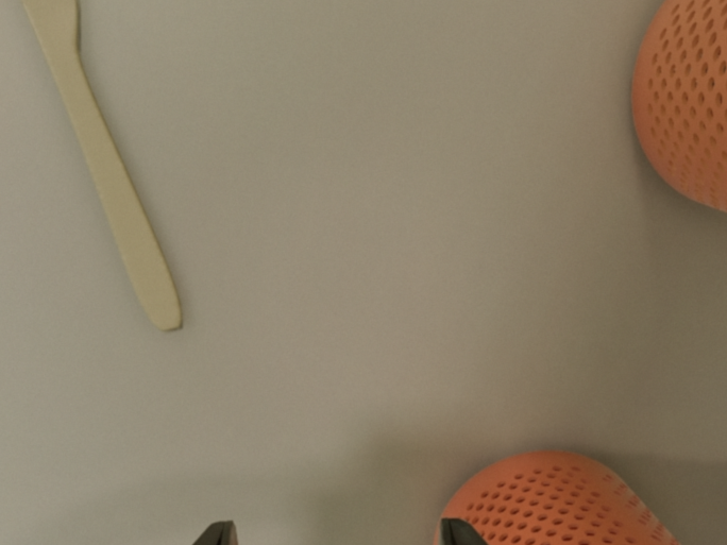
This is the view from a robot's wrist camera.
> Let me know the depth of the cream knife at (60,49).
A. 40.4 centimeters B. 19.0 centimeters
B
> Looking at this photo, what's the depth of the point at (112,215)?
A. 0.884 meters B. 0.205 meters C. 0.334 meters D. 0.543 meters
B
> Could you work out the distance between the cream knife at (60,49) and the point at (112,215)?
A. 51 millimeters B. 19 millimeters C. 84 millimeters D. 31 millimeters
A
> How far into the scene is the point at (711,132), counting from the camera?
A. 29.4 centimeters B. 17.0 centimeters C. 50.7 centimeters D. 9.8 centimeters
B
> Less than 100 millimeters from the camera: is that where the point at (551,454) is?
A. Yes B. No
B
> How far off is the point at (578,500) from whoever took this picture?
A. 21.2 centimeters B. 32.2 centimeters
A
